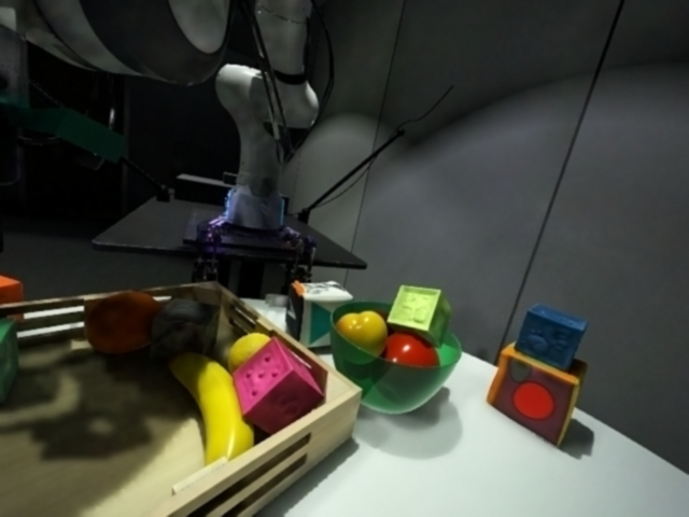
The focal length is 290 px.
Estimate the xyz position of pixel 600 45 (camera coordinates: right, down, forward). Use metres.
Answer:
(0.923, -0.767, 1.037)

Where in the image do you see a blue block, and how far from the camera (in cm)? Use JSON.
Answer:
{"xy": [547, 336], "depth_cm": 33.0}

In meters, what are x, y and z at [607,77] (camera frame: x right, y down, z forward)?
(0.932, -0.642, 1.017)

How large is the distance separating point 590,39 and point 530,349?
1.351 metres

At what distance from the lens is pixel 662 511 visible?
0.266 metres

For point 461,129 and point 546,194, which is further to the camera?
point 461,129

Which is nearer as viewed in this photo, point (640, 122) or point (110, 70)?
point (110, 70)

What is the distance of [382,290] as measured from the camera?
1922mm

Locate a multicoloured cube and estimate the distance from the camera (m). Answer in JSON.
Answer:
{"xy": [514, 393], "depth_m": 0.345}

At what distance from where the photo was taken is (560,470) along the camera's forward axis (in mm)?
289

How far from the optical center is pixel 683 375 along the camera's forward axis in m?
0.853

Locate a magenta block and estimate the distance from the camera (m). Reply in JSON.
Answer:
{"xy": [278, 385], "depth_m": 0.236}

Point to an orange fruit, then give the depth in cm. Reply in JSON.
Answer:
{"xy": [123, 332], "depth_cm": 29.8}

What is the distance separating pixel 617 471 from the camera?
0.991 feet

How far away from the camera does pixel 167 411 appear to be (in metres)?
0.263

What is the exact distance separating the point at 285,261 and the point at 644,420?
1228 mm

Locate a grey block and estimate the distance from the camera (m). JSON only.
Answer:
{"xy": [193, 318], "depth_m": 0.327}

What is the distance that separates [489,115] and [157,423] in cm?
162.5

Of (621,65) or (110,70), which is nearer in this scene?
(110,70)

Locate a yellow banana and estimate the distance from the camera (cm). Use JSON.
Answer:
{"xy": [211, 393], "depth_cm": 25.2}

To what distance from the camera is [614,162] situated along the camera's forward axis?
0.995 meters

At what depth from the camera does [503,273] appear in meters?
1.286

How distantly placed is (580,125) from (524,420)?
1212 millimetres
